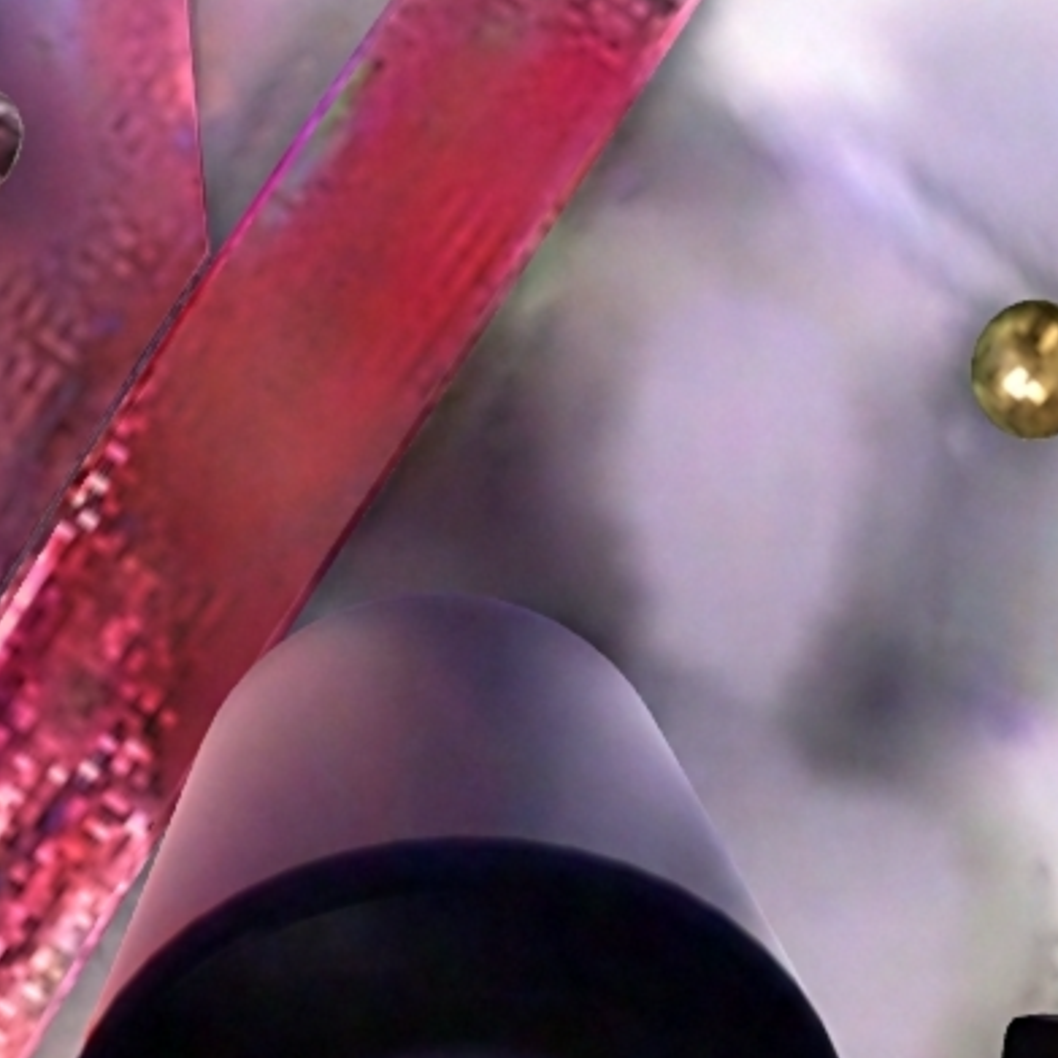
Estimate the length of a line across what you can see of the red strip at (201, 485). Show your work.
Real size ~ 3.1 cm
Edges: (106, 425), (329, 565)
Size in the image = sqrt((329 - 106)**2 + (565 - 425)**2) = 263 px
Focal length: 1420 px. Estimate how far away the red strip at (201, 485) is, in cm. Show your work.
Distance = focal length * real size / size in the image = 1420 * 3.1 / 263 = 16.7 cm
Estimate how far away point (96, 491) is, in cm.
16.3
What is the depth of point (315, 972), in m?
0.079
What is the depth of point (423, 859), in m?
0.081
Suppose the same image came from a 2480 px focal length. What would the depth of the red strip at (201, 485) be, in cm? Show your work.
Distance = focal length * real size / size in the image = 2480 * 3.1 / 263 = 29.2 cm
